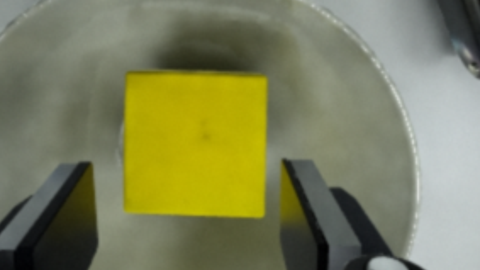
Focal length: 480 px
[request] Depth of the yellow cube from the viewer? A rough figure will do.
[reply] 16 cm
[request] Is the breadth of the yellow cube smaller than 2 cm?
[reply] no
